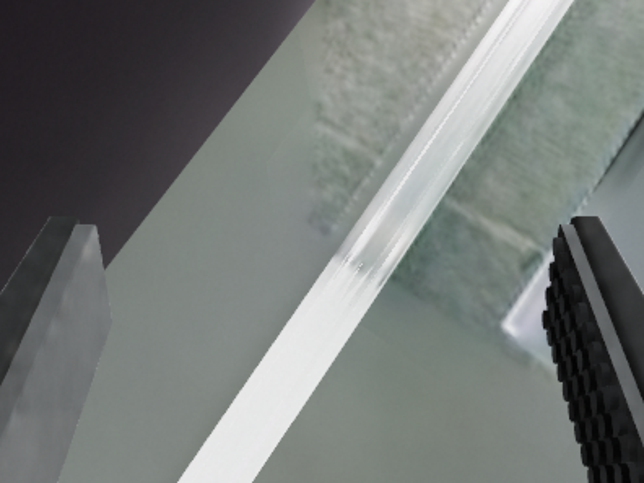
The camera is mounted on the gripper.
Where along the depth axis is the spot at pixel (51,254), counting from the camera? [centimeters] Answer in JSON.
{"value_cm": 13.3}

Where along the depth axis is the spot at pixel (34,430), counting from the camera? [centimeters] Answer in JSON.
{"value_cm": 11.5}

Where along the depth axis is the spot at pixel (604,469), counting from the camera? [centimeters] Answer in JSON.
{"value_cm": 11.4}

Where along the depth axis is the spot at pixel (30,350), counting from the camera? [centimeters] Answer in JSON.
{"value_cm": 11.7}

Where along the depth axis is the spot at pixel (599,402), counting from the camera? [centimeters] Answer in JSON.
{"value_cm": 11.7}

